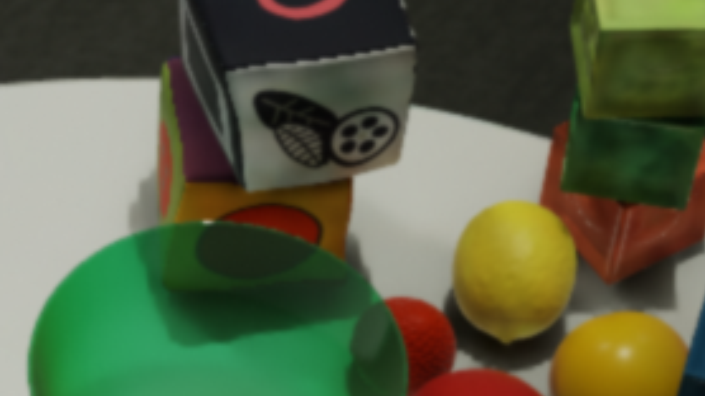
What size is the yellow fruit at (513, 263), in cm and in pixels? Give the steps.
True size ≈ 6.0 cm
Opposite edges: (513, 200), (513, 340)
Size in the image = 340 - 200 = 140 px
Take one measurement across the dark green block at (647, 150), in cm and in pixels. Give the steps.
True size ≈ 5.5 cm
Opposite edges: (568, 137), (699, 159)
Size in the image = √((699 - 568)² + (159 - 137)²) = 133 px
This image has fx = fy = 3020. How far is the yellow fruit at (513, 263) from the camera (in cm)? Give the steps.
Depth = focal length · true size / size in the image = 3020 · 6.0 / 140 = 129.4 cm
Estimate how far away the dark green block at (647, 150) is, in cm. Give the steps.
Depth = focal length · true size / size in the image = 3020 · 5.5 / 133 = 124.9 cm
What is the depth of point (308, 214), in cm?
128.8
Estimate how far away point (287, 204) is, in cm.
128.3
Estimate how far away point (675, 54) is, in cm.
121.6
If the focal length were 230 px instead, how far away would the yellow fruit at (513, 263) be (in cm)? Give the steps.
Depth = focal length · true size / size in the image = 230 · 6.0 / 140 = 9.9 cm
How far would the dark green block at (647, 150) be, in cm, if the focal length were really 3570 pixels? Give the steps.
Depth = focal length · true size / size in the image = 3570 · 5.5 / 133 = 147.6 cm
